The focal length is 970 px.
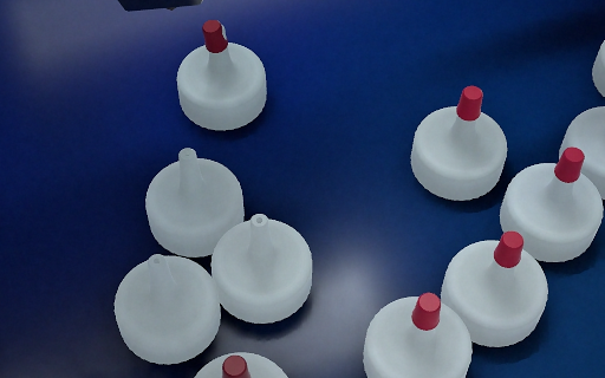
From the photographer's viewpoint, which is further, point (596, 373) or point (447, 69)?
point (447, 69)

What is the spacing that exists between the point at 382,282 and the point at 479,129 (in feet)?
0.216

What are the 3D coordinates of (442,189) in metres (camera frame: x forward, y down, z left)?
(0.339, 0.000, -0.049)

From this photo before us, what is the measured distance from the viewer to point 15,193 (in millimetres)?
344

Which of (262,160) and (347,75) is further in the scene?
(347,75)

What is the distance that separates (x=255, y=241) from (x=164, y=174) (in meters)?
0.051

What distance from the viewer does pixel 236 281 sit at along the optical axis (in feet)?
1.010

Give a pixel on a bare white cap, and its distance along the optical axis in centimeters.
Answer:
[266, 265], 30.7 centimeters

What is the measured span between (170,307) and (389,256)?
7.8 cm

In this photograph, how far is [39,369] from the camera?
306 millimetres

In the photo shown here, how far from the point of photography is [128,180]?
0.347m

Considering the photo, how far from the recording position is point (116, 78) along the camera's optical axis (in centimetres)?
37.4

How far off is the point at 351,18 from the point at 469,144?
88 millimetres

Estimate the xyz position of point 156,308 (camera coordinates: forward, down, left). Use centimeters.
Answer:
(30.0, 3.7, 4.5)

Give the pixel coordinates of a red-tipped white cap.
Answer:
(461, 163)

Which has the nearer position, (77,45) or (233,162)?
(233,162)

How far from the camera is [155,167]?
350 millimetres

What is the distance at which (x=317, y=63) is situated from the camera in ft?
1.244

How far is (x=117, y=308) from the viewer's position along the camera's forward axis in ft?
0.994
